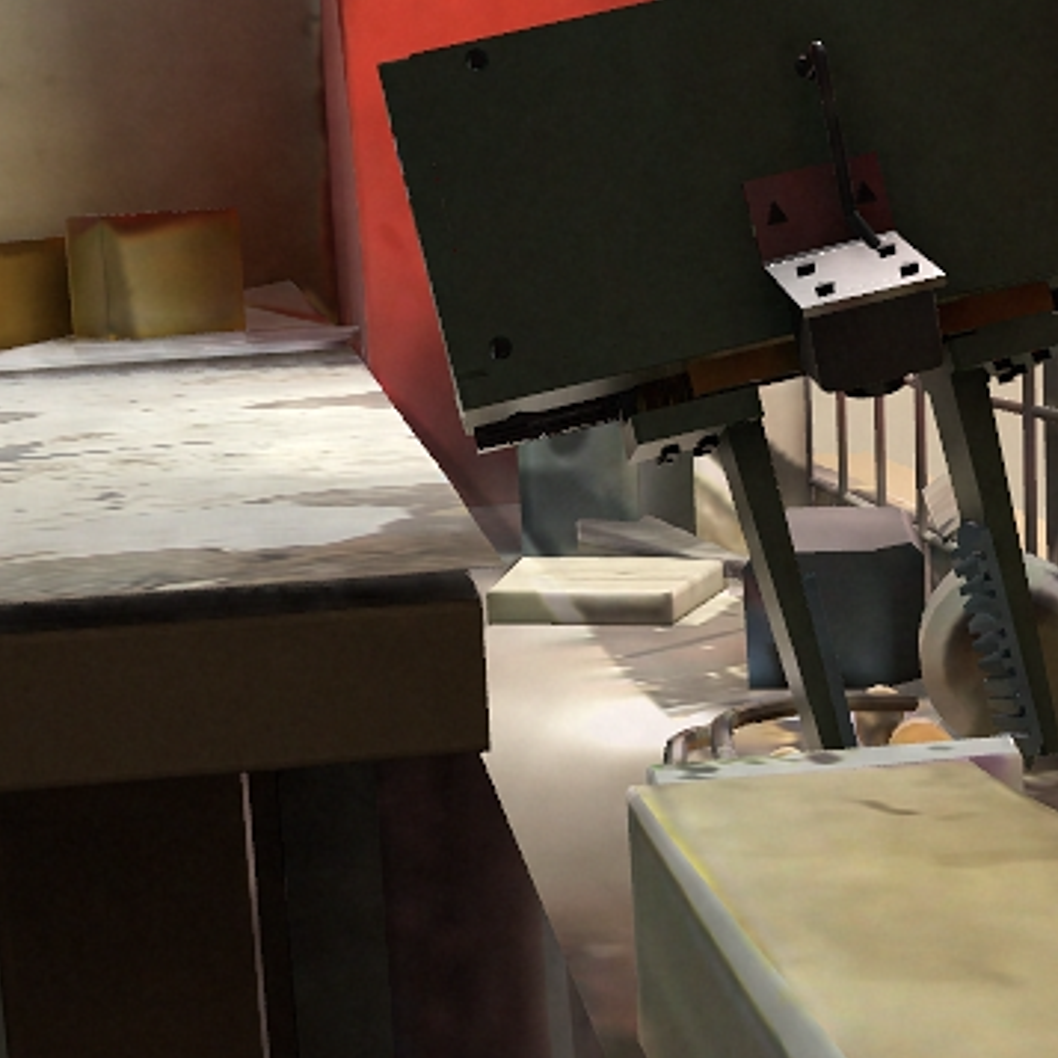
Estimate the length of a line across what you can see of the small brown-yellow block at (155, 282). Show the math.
Actual size: about 5.9 cm
Opposite edges: (151, 213), (159, 337)
Size in pixels = sqrt((159 - 151)^2 + (337 - 213)^2) = 124 px
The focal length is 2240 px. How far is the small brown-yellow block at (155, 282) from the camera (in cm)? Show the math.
Depth = focal length * actual size / size in pixels = 2240 * 5.9 / 124 = 106.6 cm
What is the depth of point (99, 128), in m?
1.287
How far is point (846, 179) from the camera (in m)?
0.433
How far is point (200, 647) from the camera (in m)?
0.414
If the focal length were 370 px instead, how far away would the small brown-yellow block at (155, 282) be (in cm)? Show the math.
Depth = focal length * actual size / size in pixels = 370 * 5.9 / 124 = 17.6 cm
